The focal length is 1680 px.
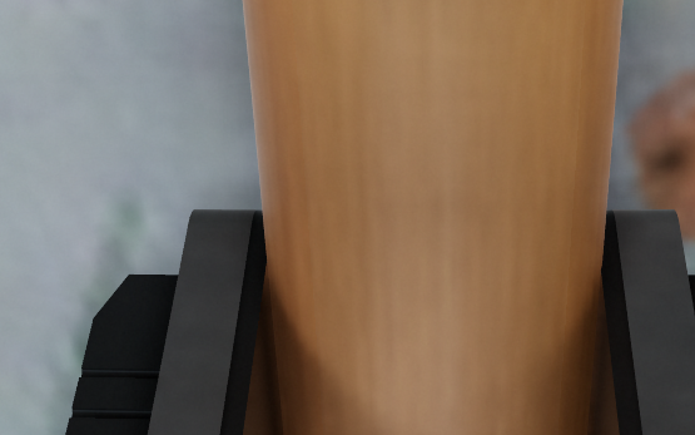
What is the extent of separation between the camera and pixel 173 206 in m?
0.157

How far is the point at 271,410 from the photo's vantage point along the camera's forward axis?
0.437 feet

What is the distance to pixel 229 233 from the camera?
5.21 inches

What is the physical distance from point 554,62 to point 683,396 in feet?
0.090

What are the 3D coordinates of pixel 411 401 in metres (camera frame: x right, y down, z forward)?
(0.005, 0.014, 0.124)

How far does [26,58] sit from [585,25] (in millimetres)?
59

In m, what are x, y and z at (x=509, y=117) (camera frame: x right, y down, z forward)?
(0.010, -0.006, 0.107)

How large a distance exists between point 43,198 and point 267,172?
0.043 meters

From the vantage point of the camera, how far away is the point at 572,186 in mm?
114

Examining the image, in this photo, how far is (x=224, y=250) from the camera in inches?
5.16

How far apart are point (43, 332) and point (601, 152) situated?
0.072 metres

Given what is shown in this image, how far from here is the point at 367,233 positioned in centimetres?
11.4

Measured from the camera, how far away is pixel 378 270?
116 mm

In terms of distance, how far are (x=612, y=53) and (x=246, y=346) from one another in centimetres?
3.4

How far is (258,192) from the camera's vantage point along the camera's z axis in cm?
15.6

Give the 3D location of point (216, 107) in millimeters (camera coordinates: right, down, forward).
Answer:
(-12, -10, 150)

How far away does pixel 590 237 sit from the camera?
0.120 metres
